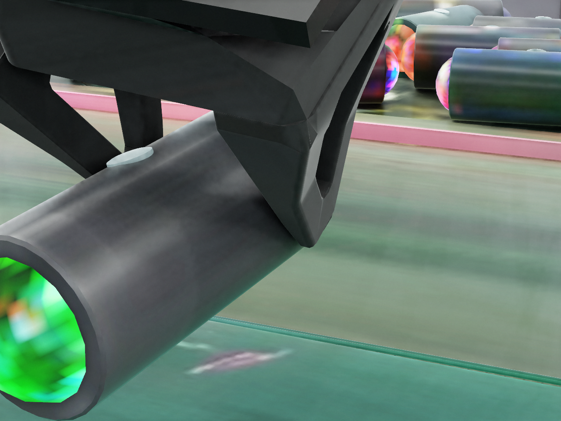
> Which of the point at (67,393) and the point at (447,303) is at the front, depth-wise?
point at (67,393)
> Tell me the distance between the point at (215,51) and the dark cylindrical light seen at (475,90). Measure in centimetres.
51.3
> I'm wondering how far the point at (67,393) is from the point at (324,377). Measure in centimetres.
14.5
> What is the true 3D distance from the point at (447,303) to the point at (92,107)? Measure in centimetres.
39.9
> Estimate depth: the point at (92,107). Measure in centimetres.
79.6
